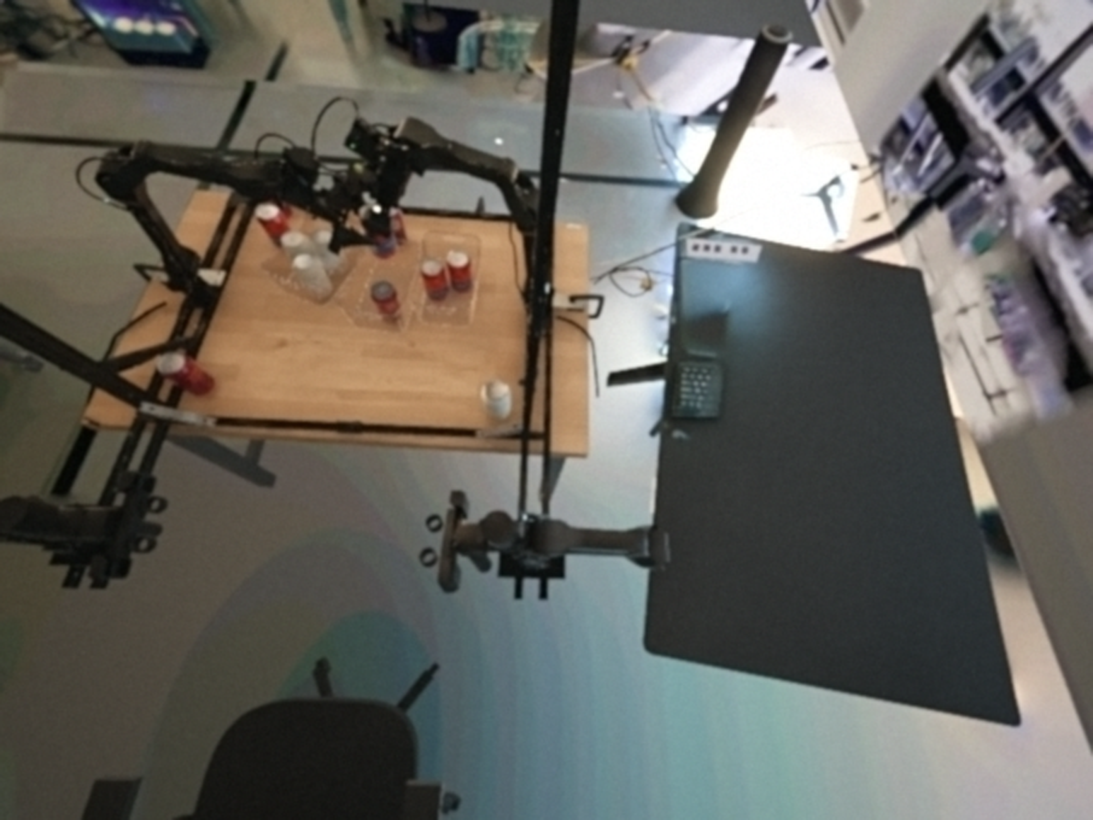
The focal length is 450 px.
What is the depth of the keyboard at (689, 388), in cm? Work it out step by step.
True size ≈ 12.6 cm
Edge pixels: (672, 387), (720, 391)
Size in the image = √((720 − 672)² + (391 − 387)²) = 48 px
Depth = focal length × true size ÷ size in the image = 450 × 12.6 ÷ 48 = 118.1 cm
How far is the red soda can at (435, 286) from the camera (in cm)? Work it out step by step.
True size ≈ 12.4 cm
Edge pixels: (430, 258), (439, 303)
Size in the image = √((439 − 430)² + (303 − 258)²) = 46 px
Depth = focal length × true size ÷ size in the image = 450 × 12.4 ÷ 46 = 121.3 cm
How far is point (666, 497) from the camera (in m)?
1.065
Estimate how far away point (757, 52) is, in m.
1.849
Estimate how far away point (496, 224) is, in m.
1.416
